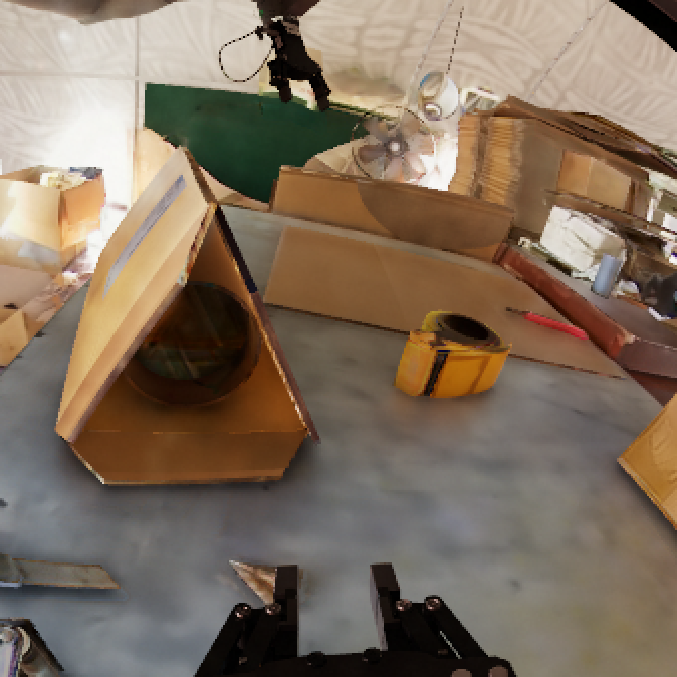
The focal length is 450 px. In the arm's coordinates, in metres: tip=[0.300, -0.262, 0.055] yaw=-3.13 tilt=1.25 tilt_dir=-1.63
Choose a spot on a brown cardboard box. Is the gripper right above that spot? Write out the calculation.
Brown cardboard box: at (145, 358)
Spot straight below the gripper: (289, 661)
Gap right in the picture ≈ -0.140 m
Gap up in the picture ≈ 0.234 m
Picture right, in the arm's axes = (cos(yaw), sin(yaw)) = (cos(-3.13), sin(-3.13)) = (-1.000, -0.012)
Picture up, in the arm's axes = (-sin(yaw), cos(yaw)) = (0.012, -1.000)
Move = gap right * picture right + gap up * picture up = -0.140 * (-1.000, -0.012) + 0.234 * (0.012, -1.000) = (0.143, -0.232) m
Goal = tip + move = (0.300, -0.262) + (0.143, -0.232) = (0.443, -0.494) m
Distance to move = sqrt(0.143^2 + (-0.232)^2) = 0.273 m
Lined up (within 0.02 m)? 0.273 >= 0.02, so no
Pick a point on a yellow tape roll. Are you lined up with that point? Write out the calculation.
Yellow tape roll: at (444, 352)
Spot straight below the gripper: (289, 661)
Gap right in the picture ≈ 0.154 m
Gap up in the picture ≈ 0.311 m
Picture right, in the arm's axes = (cos(yaw), sin(yaw)) = (cos(-3.13), sin(-3.13)) = (-1.000, -0.012)
Picture up, in the arm's axes = (-sin(yaw), cos(yaw)) = (0.012, -1.000)
Move = gap right * picture right + gap up * picture up = 0.154 * (-1.000, -0.012) + 0.311 * (0.012, -1.000) = (-0.150, -0.313) m
Goal = tip + move = (0.300, -0.262) + (-0.150, -0.313) = (0.150, -0.575) m
Distance to move = sqrt((-0.150)^2 + (-0.313)^2) = 0.347 m
Lined up (within 0.02 m)? 0.347 >= 0.02, so no
